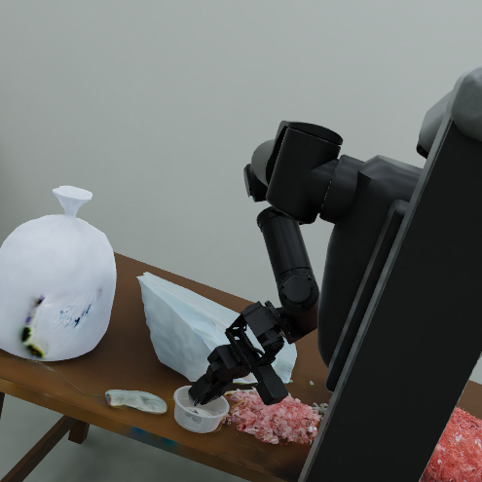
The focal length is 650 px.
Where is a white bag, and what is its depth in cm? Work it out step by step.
Position in the image: (63, 261)
Endpoints: (35, 360), (75, 187)
Apparent span = √((75 − 35)² + (360 − 187)²) = 178 px
Actual span ≈ 38.4 cm
Depth = focal length × actual span / apparent span = 650 × 38.4 / 178 = 140.2 cm
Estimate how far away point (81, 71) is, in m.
2.498
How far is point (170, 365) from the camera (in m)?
1.549
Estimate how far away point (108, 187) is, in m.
2.618
